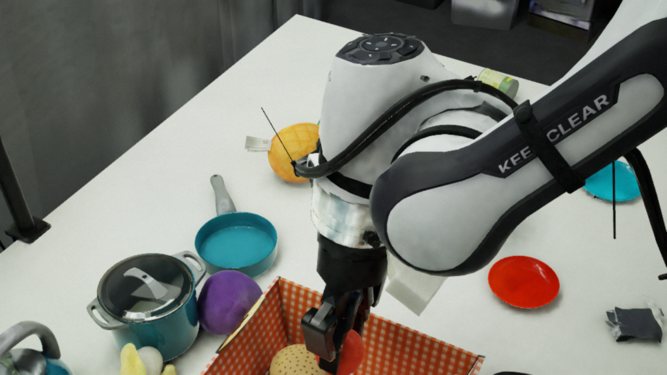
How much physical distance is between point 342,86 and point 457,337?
1.600ft

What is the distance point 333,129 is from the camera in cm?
65.2

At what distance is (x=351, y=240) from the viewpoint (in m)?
0.696

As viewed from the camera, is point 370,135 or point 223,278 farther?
point 223,278

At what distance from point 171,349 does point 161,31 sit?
1438 millimetres

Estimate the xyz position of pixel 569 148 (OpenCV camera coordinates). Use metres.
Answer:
(0.150, -0.025, 0.508)

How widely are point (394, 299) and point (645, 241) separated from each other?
0.382 metres

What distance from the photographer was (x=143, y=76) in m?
2.161

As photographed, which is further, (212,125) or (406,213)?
(212,125)

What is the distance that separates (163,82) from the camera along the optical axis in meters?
2.311

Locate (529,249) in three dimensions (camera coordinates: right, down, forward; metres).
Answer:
(0.277, 0.087, 1.127)

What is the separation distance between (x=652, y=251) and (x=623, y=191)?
126mm

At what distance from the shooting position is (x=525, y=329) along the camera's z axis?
101.8 centimetres

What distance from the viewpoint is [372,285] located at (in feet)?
2.438

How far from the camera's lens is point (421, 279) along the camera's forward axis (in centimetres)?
67.4

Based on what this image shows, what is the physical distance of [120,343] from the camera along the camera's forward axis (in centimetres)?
96.0

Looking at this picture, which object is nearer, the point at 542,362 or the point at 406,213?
the point at 406,213
